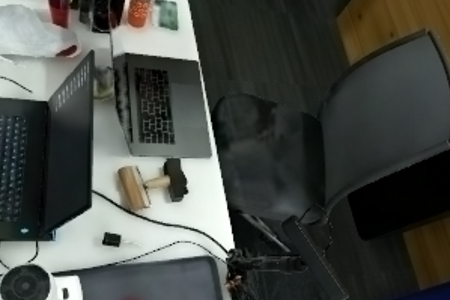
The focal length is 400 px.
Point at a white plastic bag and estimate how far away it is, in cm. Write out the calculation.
Position in the image: (35, 36)
Opposite edges: (8, 53), (12, 4)
Size in pixels = √((12 − 8)² + (53 − 4)²) = 49 px
True size ≈ 13.1 cm
Distance = focal length × true size ÷ size in pixels = 400 × 13.1 ÷ 49 = 106.9 cm
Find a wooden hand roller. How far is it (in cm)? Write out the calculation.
Position in the image: (178, 180)
Opposite edges: (123, 190), (184, 176)
Size in pixels = √((184 − 123)² + (190 − 176)²) = 63 px
True size ≈ 18.0 cm
Distance = focal length × true size ÷ size in pixels = 400 × 18.0 ÷ 63 = 114.3 cm
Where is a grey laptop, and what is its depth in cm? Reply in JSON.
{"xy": [172, 119], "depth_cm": 124.5}
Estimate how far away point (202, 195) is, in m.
1.194
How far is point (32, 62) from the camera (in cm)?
118.5
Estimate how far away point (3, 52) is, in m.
1.134
